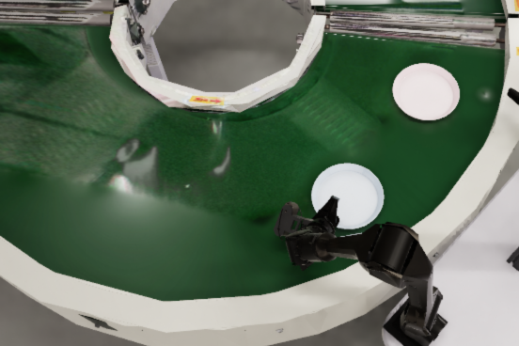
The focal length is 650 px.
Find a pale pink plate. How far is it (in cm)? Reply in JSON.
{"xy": [421, 81], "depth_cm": 177.0}
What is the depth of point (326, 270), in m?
1.554
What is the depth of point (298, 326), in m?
1.553
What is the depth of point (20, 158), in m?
1.654
